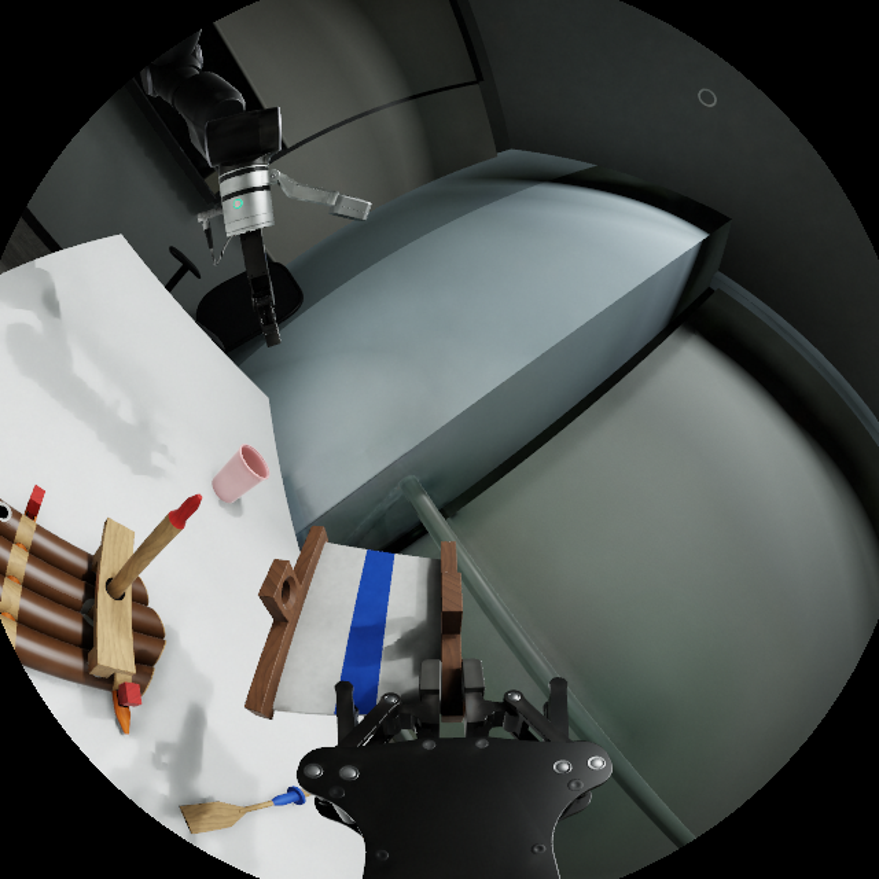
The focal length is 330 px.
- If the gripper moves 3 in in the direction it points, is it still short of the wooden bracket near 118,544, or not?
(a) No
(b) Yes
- a
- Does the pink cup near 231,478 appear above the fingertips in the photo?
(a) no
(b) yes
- b
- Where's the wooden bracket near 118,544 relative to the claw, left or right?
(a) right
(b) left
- b
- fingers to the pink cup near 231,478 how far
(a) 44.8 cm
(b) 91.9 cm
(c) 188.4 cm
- a
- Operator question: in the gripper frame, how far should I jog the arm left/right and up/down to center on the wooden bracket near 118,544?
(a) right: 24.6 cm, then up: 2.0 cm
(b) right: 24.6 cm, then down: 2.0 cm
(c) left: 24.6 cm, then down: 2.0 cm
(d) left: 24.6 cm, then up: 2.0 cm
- d
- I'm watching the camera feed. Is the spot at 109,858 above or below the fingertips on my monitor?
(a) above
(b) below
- b
